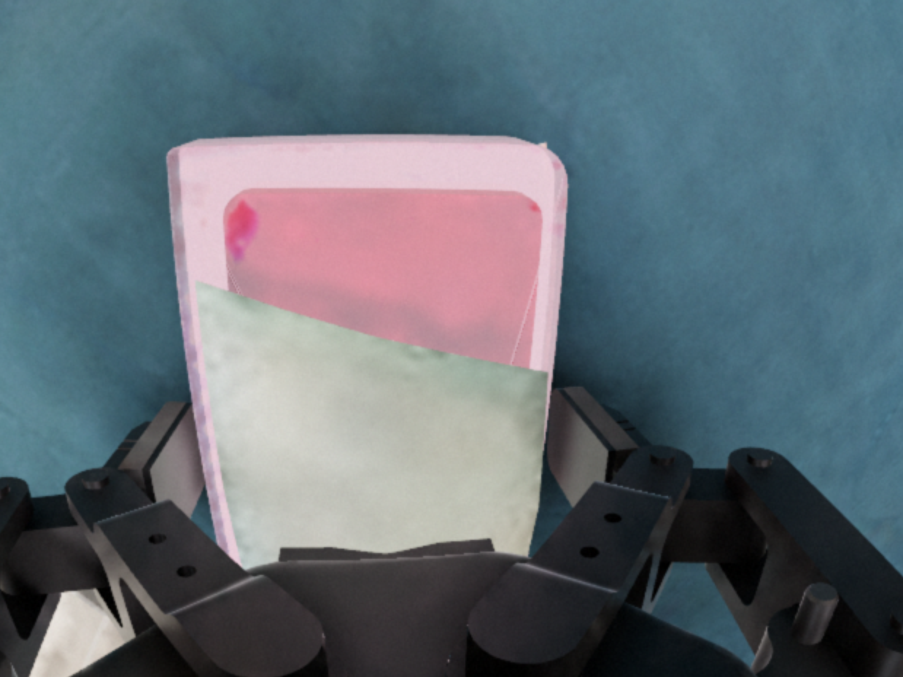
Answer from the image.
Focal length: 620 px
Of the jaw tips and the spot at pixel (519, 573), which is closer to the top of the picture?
the jaw tips
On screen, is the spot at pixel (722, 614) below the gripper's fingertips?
yes
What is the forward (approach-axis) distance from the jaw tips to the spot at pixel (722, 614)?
0.018 metres
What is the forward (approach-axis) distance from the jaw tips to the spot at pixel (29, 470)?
0.009 metres
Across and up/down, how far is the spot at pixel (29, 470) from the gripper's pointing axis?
0.104 metres left / 0.022 metres down
